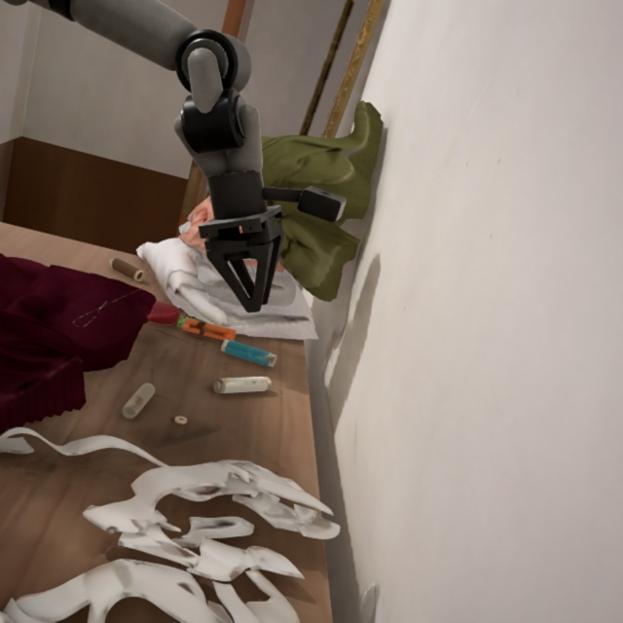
- What's the depth to the white thread spool at pixel 226,384?
- About 766 mm.
- Say the depth of the teal thread spool at pixel 263,359.
- About 865 mm.
- how far away is the spot at 294,222 from the camera in this shot
- About 940 mm.
- Who's farther from the camera here, the tangled white elastic band at pixel 213,475 or the brown thread spool at pixel 134,272?
- The brown thread spool.
- What is the direct line distance between the orange cylinder at pixel 197,326 and the brown thread spool at pixel 134,272?
- About 172 mm.
- How far off is the whitish cylinder at pixel 147,389 from whoever took this picture?
- About 706 mm.
- Which sits closer to the camera, the orange cylinder at pixel 197,326 or the gold framed mirror at pixel 352,43, in this frame?
- The orange cylinder.
- please estimate depth for the spot at 240,470
- About 582 mm.
